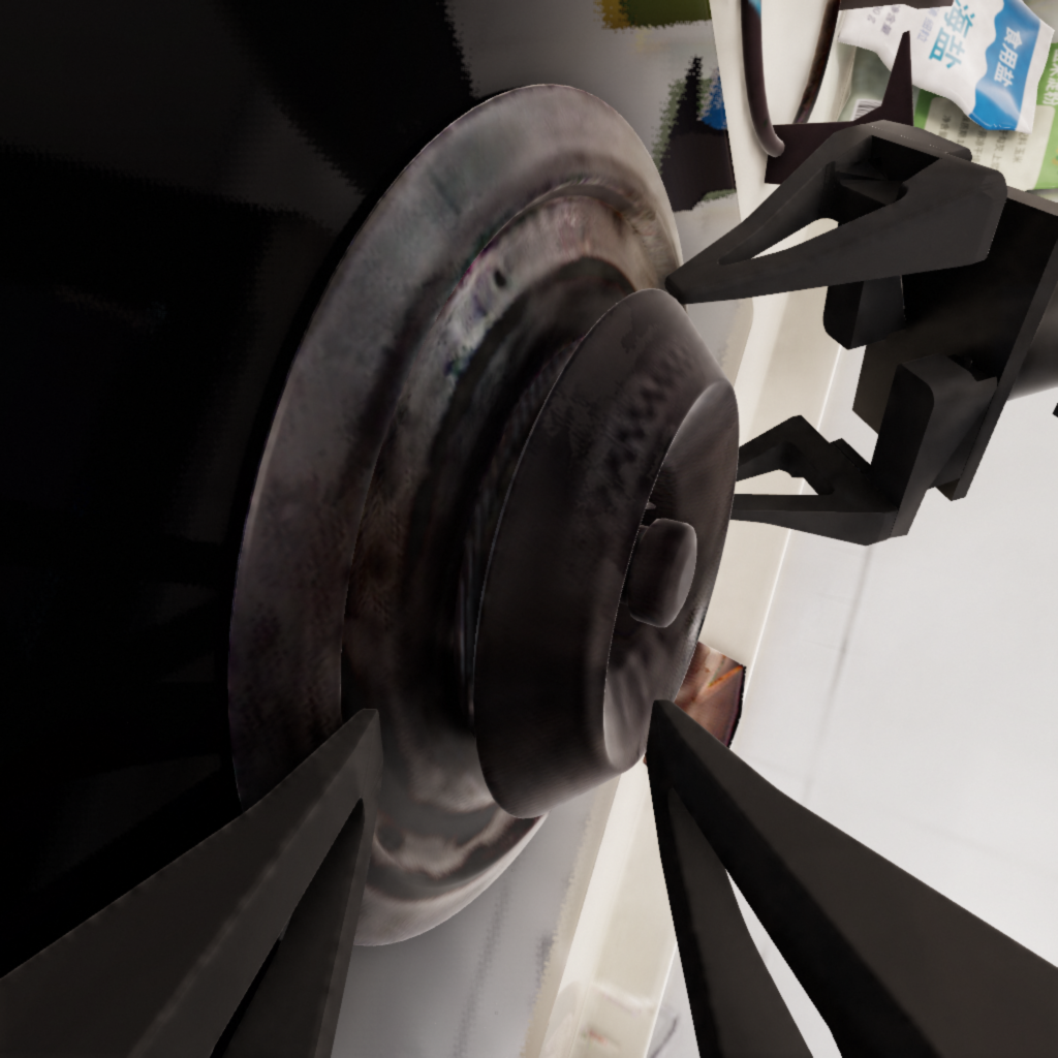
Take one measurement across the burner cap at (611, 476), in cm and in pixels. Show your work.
Physical span ≈ 12.2 cm
Endpoints: (526, 818), (659, 289)
Apparent span = √((659 − 526)² + (818 − 289)²) = 545 px
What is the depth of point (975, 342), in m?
0.198
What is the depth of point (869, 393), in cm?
26.0
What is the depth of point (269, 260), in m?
0.077
